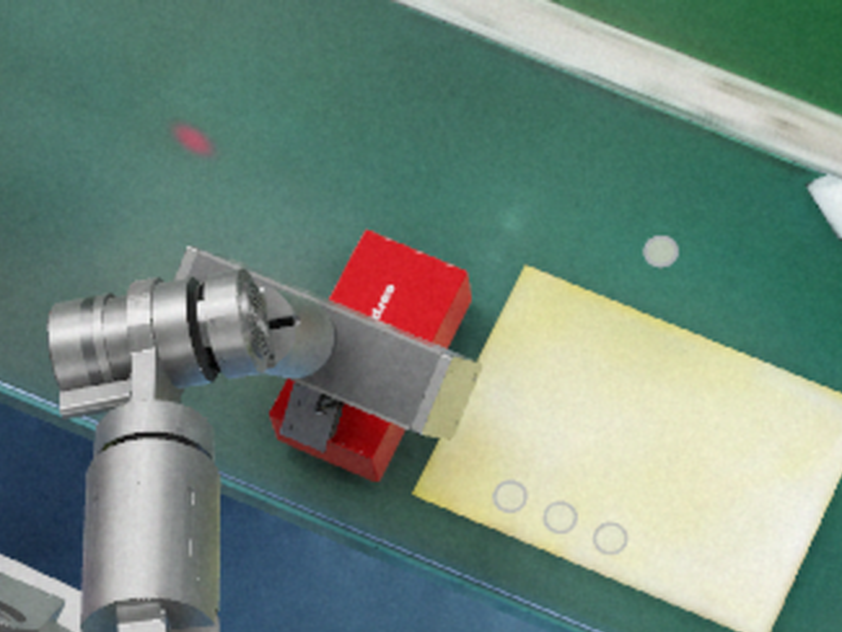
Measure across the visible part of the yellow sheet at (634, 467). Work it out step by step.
Actual size ≈ 15.0 cm
Endpoints: (592, 569), (691, 334)
Size in the image = sqrt((691 - 592)^2 + (569 - 334)^2) = 255 px
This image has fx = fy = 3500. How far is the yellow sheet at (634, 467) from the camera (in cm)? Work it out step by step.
Depth = focal length * actual size / size in the image = 3500 * 15.0 / 255 = 205.9 cm
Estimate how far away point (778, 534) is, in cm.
194.5
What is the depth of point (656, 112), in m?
2.035
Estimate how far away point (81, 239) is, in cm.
201.9
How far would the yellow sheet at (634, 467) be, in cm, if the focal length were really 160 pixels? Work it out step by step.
Depth = focal length * actual size / size in the image = 160 * 15.0 / 255 = 9.4 cm
